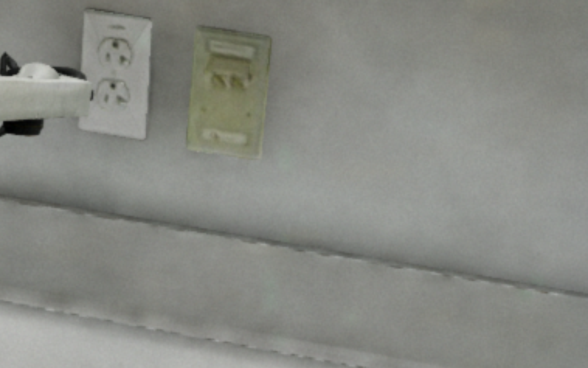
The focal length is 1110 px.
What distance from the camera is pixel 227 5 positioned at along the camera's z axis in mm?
1007

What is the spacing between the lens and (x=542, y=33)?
95.9cm

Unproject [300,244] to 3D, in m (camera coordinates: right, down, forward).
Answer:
(0.006, 0.057, 1.050)

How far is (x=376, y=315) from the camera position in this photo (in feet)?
3.40

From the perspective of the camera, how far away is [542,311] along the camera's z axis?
100.4 cm

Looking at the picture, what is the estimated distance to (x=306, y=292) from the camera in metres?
1.04

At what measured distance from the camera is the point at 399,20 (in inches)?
38.58

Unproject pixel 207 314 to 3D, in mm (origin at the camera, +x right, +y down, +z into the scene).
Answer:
(-84, 126, 1070)

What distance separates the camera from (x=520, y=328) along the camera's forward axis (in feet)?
3.32

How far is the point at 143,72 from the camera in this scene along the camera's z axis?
103.5 cm

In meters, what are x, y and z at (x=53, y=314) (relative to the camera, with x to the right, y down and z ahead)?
(-0.234, 0.127, 1.081)

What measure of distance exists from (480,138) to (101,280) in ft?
1.28

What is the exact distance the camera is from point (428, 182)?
3.315ft
